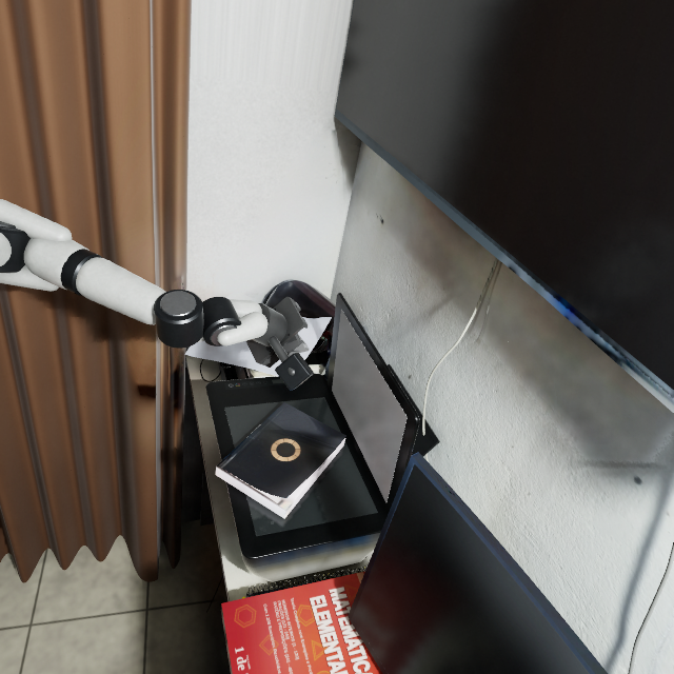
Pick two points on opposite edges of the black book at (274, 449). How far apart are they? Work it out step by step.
Real size ≈ 15.6 cm
Edges: (252, 431), (314, 482)
Apparent size = sqrt((314 - 252)^2 + (482 - 431)^2) = 80 px
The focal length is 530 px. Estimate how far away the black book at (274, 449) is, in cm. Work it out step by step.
Distance from the camera = focal length * real size / apparent size = 530 * 15.6 / 80 = 103.3 cm
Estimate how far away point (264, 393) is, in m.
1.16
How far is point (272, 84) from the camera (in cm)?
113.5
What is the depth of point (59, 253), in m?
0.73
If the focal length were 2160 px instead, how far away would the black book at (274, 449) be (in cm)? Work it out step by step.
Distance from the camera = focal length * real size / apparent size = 2160 * 15.6 / 80 = 421.2 cm
